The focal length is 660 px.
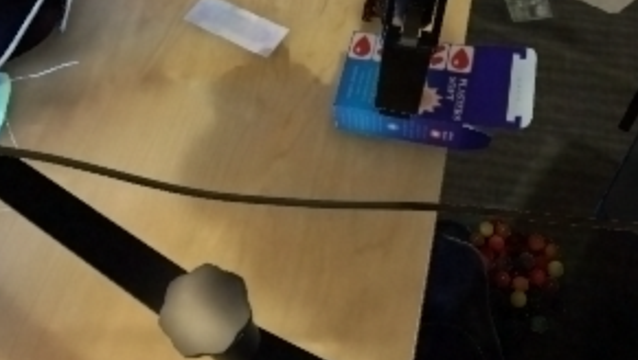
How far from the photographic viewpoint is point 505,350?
1156mm

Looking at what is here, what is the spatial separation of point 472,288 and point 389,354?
25.87 inches

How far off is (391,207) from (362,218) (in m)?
0.17

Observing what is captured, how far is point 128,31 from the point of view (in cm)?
59.6

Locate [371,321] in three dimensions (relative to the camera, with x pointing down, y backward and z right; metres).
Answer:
(0.094, -0.459, 0.036)

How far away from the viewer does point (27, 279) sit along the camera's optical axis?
50.0cm

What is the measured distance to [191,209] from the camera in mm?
510

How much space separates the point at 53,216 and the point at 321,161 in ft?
0.79

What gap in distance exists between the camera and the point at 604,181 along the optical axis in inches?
50.32

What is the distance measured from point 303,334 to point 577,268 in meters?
0.89

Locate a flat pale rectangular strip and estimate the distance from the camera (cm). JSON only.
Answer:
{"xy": [213, 7], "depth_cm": 59.5}

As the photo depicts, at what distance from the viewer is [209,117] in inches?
21.48

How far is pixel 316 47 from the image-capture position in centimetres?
56.6

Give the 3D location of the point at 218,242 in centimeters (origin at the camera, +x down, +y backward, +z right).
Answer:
(4.5, -49.6, -7.4)

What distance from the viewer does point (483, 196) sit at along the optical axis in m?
1.29

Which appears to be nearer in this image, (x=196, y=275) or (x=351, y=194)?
(x=196, y=275)
